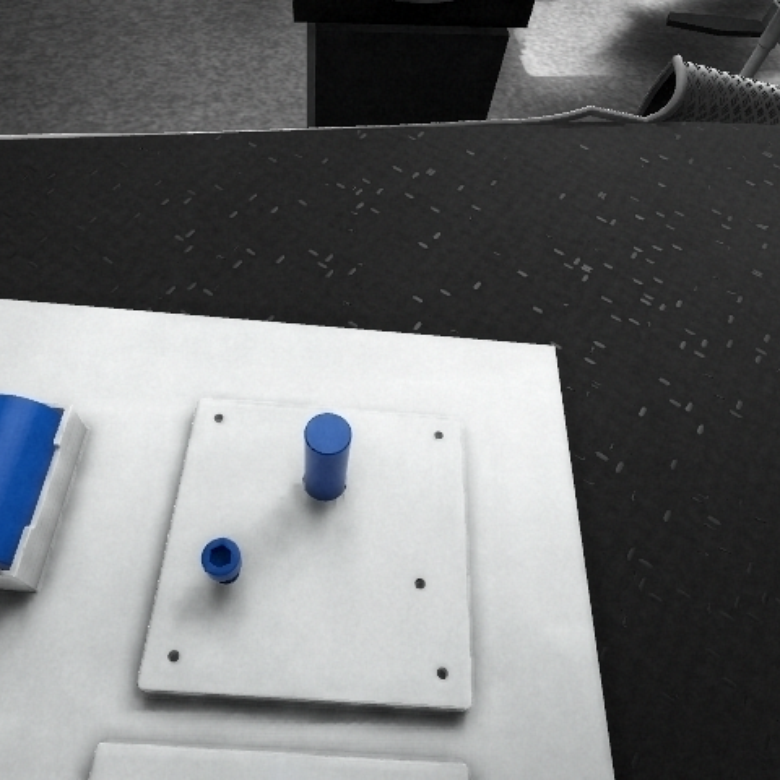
please estimate depth for the small blue cylinder at x=215, y=563
Measure in millimetres.
Answer:
Estimated at 210 mm.
From the small blue cylinder at x=215, y=563, how far is the thick blue cylinder at x=17, y=431, in millimetres?
Answer:
I'd say 85 mm.
Guess how far the thick blue cylinder at x=17, y=431 is from the lens. Measure in millimetres.
Answer:
Around 220 mm.
How much jaw opening does the small blue cylinder at x=215, y=563 require, in millimetres?
Answer:
The small blue cylinder at x=215, y=563: about 13 mm.
What distance separates the blue peg at x=329, y=459 from the camera, in millimetres?
Answer:
Around 208 mm.
How broad is the blue peg at x=329, y=459, in millimetres?
Answer:
I'd put it at 16 mm.
